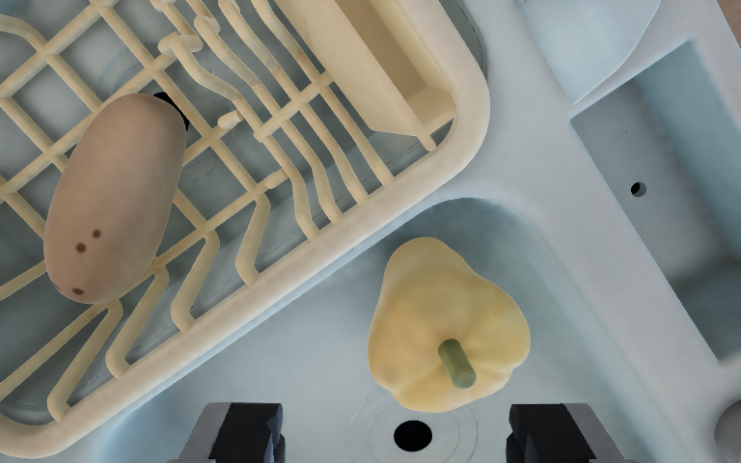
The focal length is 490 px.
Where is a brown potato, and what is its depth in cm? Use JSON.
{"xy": [115, 177], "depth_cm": 15.0}
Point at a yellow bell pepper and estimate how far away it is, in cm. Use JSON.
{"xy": [445, 336], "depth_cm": 14.8}
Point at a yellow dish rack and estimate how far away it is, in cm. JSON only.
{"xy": [413, 95], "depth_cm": 15.9}
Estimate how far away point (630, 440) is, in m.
0.226
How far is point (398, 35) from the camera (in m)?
0.145
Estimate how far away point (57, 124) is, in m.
0.179
